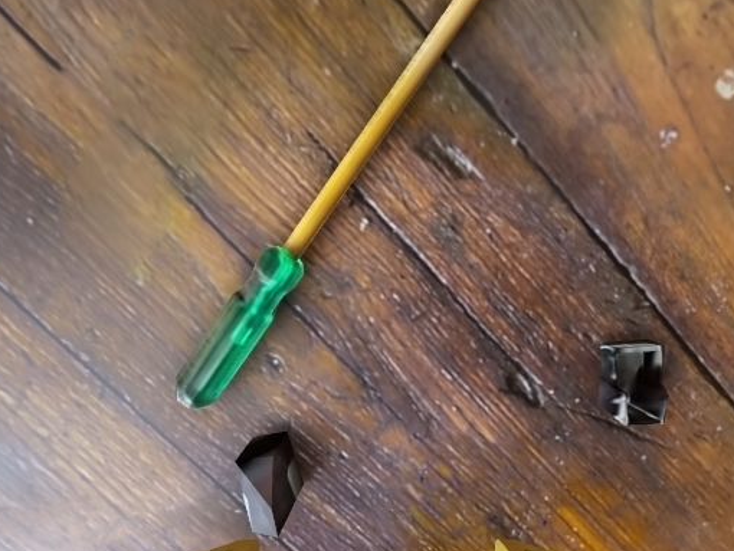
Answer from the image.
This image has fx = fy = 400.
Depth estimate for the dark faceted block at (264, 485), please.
6.1 inches

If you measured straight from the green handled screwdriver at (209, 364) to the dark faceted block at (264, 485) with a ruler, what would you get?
2.0 inches

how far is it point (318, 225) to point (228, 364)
2.5 inches

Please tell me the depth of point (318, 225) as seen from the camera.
6.0 inches

